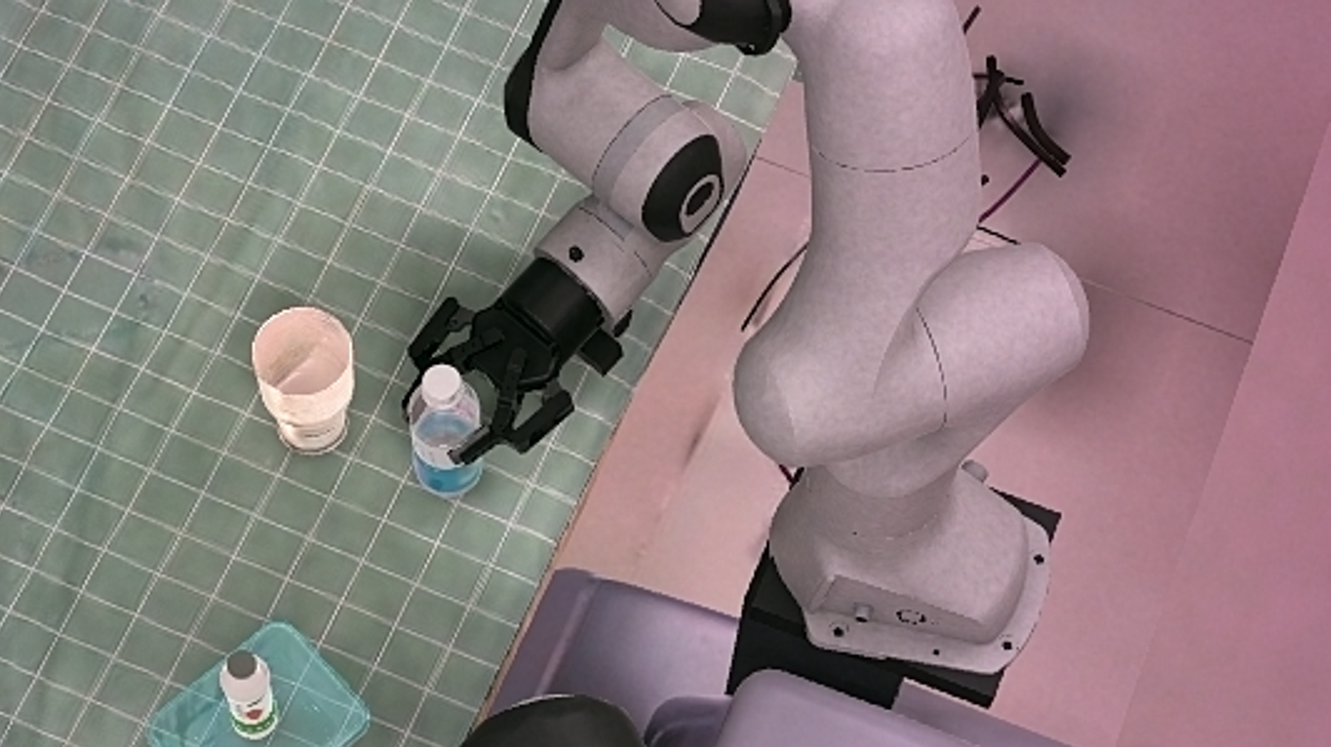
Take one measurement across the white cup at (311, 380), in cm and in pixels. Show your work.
Actual size ≈ 7.2 cm
Edge pixels: (259, 383), (351, 378)
Apparent size = √((351 − 259)² + (383 − 378)²) = 92 px
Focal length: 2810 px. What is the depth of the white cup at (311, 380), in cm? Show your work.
Depth = focal length × actual size ÷ apparent size = 2810 × 7.2 ÷ 92 = 219.9 cm
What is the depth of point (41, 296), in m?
2.364
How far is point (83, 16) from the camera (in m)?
2.478
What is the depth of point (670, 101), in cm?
214.9
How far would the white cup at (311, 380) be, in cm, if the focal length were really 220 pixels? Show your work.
Depth = focal length × actual size ÷ apparent size = 220 × 7.2 ÷ 92 = 17.2 cm
